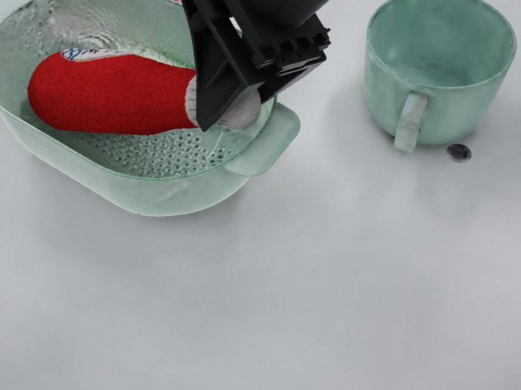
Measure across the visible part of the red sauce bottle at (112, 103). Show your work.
Real size ≈ 7.0 cm
Edges: (111, 133), (116, 50)
Size in the image = √((116 - 111)² + (133 - 50)²) = 83 px
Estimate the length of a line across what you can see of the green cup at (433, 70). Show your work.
Real size ≈ 11.6 cm
Edges: (363, 70), (507, 70)
Size in the image = 507 - 363 = 144 px
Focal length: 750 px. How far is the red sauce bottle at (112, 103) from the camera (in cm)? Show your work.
Depth = focal length · real size / size in the image = 750 · 7.0 / 83 = 63.3 cm
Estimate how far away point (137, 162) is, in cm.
67.4
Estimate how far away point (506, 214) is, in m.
0.622
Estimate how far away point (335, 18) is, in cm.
78.1
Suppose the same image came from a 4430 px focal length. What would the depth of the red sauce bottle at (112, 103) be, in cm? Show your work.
Depth = focal length · real size / size in the image = 4430 · 7.0 / 83 = 373.6 cm
